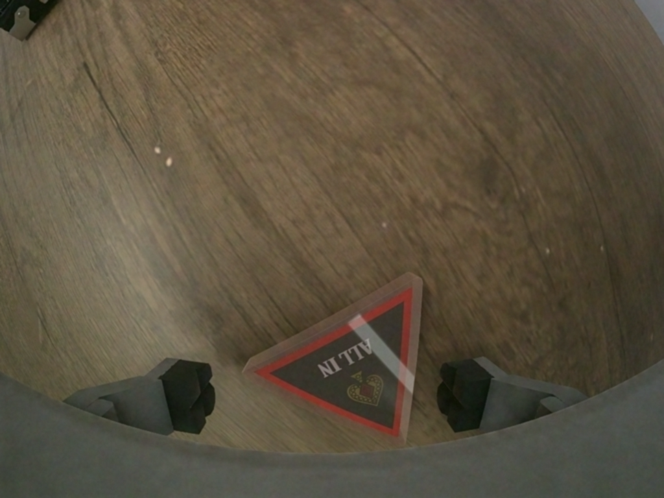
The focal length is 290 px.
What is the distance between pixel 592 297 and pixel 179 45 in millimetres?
221

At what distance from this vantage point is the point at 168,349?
9.9 cm

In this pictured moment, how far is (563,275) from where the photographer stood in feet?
0.333

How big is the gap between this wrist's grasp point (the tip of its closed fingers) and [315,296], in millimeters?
31

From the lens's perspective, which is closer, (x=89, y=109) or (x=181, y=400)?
(x=181, y=400)

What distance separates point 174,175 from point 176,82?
39 mm

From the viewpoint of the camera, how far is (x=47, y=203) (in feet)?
0.308

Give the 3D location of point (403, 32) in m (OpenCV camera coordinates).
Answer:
(0.028, -0.087, 0.094)

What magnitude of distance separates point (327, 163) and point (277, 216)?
0.080 feet

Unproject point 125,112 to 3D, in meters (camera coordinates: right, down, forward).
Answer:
(-0.086, -0.057, 0.093)

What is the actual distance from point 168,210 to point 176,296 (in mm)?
32

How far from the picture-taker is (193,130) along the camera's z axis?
0.094m

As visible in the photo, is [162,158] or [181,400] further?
[162,158]

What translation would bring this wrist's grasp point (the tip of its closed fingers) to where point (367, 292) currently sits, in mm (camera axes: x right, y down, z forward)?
(14, -28, 14)

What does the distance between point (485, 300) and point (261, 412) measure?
0.320ft

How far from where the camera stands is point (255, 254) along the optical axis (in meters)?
0.098

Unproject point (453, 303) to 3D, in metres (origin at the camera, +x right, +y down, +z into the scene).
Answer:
(0.045, 0.020, 0.101)

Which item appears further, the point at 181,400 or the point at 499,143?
the point at 499,143

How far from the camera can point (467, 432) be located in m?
0.105

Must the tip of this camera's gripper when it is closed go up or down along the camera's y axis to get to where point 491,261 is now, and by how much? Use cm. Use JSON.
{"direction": "up", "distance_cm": 3.8}

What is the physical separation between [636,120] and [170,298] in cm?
26.6

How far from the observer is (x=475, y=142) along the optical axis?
0.097 m

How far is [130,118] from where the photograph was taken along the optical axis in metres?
0.093

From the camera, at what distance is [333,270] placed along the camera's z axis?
0.099 m

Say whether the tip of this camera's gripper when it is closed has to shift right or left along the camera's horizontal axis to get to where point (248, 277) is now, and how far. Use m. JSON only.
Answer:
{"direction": "left", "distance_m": 0.027}
